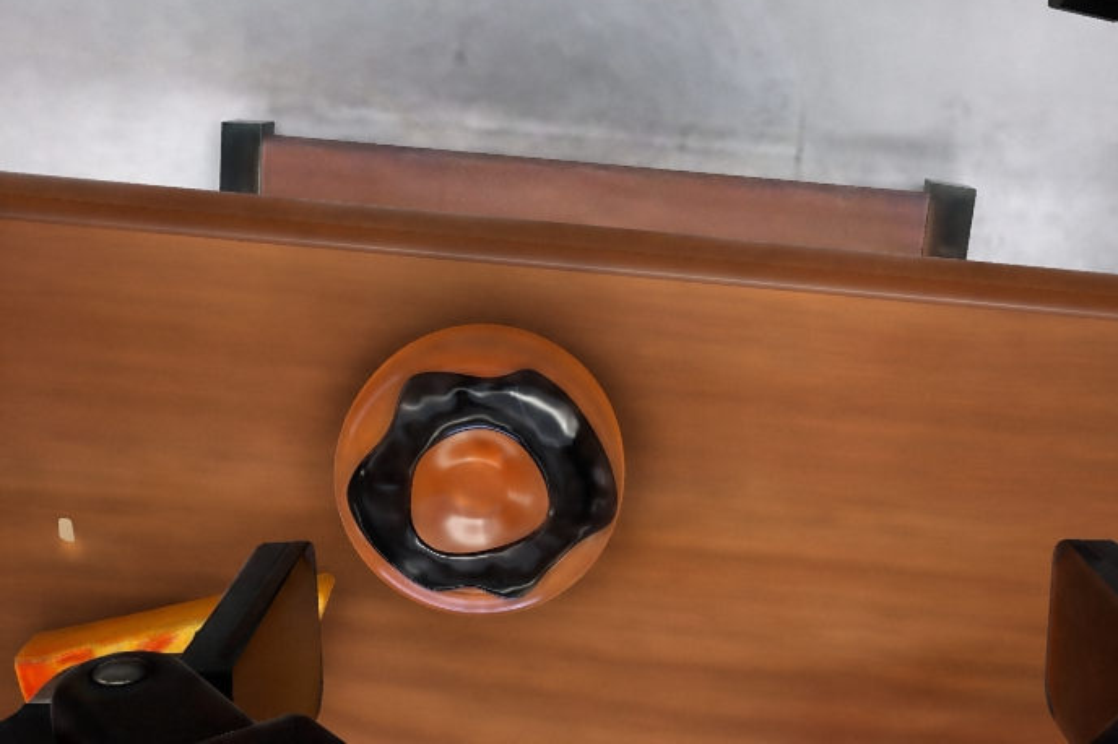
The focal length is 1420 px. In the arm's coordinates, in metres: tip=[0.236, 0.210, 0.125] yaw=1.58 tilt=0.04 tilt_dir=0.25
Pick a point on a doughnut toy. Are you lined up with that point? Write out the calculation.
Doughnut toy: at (460, 507)
Going straight down, the gripper lands at: (650, 336)
Gap right in the picture ~ -0.039 m
Gap up in the picture ~ -0.031 m
Picture right, in the arm's axes = (cos(yaw), sin(yaw)) = (cos(1.58), sin(1.58)) = (-0.009, 1.000)
Picture up, in the arm's axes = (-sin(yaw), cos(yaw)) = (-1.000, -0.009)
Move = gap right * picture right + gap up * picture up = -0.039 * (-0.009, 1.000) + (-0.031) * (-1.000, -0.009) = (0.031, -0.039) m
Goal = tip + move = (0.236, 0.210) + (0.031, -0.039) = (0.267, 0.171) m
Distance to move = sqrt(0.031**2 + (-0.039)**2) = 0.050 m
Lined up (within 0.02 m)? 0.050 >= 0.02, so no
